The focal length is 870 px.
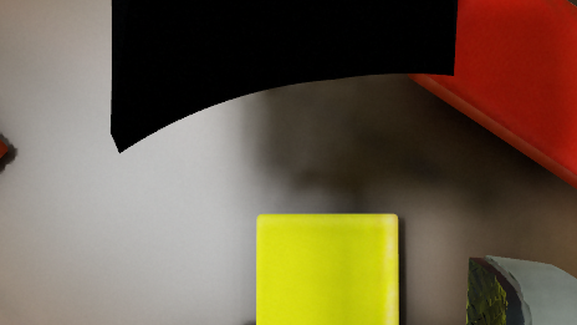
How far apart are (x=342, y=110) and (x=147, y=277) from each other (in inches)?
2.16

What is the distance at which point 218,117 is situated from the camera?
188 mm

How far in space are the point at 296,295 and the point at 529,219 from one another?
0.175 feet

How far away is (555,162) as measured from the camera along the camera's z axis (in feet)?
0.560

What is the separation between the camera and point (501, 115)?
170 millimetres

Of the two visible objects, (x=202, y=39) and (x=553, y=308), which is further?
(x=553, y=308)

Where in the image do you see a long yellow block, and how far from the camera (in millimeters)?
(320, 260), 170 millimeters

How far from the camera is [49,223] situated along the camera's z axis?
0.189 m

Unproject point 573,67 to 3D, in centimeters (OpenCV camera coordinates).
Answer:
(5.7, -1.9, 17.0)

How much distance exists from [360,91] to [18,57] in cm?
7.5

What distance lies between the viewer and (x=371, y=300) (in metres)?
0.169

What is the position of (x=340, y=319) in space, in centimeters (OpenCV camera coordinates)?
(1.0, 3.1, 16.9)

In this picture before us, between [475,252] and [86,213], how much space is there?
0.275 feet

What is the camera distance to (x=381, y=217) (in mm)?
170

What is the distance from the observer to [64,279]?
0.618ft

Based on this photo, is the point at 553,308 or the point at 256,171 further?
the point at 256,171

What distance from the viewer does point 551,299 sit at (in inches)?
4.63

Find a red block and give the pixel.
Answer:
[575, 107]
